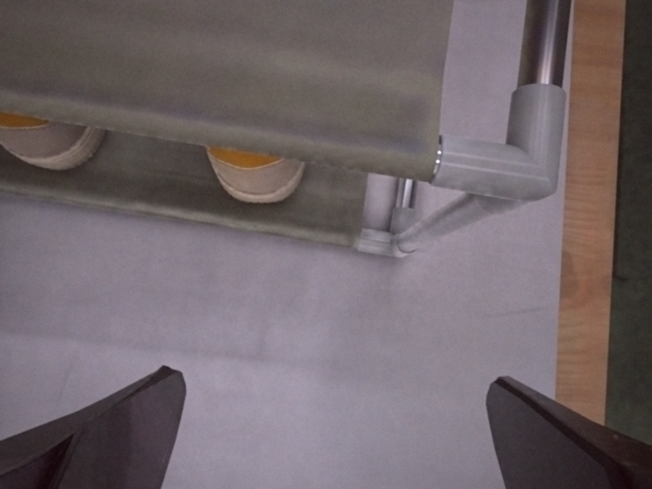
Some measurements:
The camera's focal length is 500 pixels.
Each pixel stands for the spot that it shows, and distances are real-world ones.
**Question:** What's the spatial distance between point [161, 353] and point [446, 444]?
**Answer:** 7.3 inches

**Question:** Farther one, point [161, 353] or point [28, 51]?
**Answer:** point [161, 353]

**Question:** What is the distance between point [282, 114] and point [595, 151], measured point to point?
**Answer:** 12.2 inches

**Question:** which of point [446, 444] and point [556, 131] does the camera see from farther away
**Answer:** point [446, 444]

